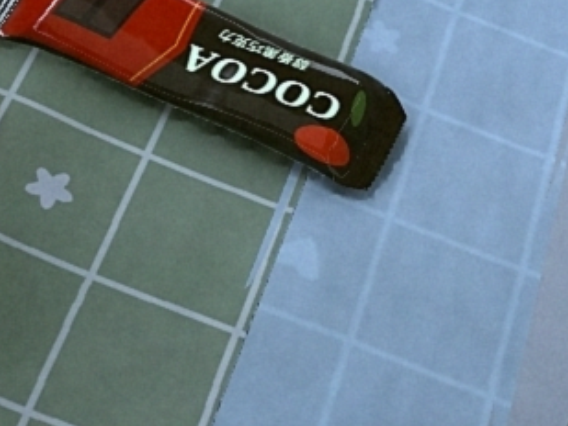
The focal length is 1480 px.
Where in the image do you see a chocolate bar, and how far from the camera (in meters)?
(206,57), 0.489 meters

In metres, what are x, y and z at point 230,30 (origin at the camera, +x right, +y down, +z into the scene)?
(-0.018, -0.062, 0.497)

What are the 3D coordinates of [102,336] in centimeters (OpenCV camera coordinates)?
(-5.4, 3.7, 44.2)

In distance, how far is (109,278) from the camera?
45.3cm

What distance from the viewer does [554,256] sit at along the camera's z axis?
498 mm

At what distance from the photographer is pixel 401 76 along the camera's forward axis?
0.524 m

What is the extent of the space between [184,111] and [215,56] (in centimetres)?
2.1

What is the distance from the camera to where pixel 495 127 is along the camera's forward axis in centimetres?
52.2

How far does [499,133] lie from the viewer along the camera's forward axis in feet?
1.709

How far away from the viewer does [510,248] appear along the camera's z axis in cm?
49.5

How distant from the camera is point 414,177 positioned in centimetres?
50.1

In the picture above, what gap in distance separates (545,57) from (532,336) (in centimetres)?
11.9

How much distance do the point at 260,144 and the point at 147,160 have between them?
39 millimetres

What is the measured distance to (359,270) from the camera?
47.6 centimetres
